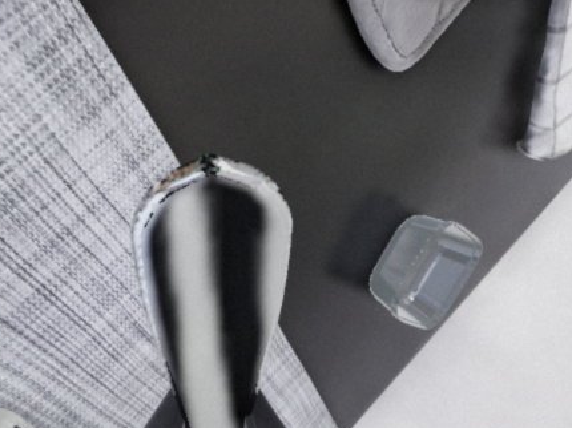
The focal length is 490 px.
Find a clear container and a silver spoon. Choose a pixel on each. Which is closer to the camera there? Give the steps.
Clear container: at (422, 250), depth ≈ 33.5 cm
Silver spoon: at (213, 285), depth ≈ 4.5 cm
Depths: 4.5 < 33.5
Closer: silver spoon
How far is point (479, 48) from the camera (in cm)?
32.7
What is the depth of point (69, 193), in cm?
20.5
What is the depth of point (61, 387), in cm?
24.7
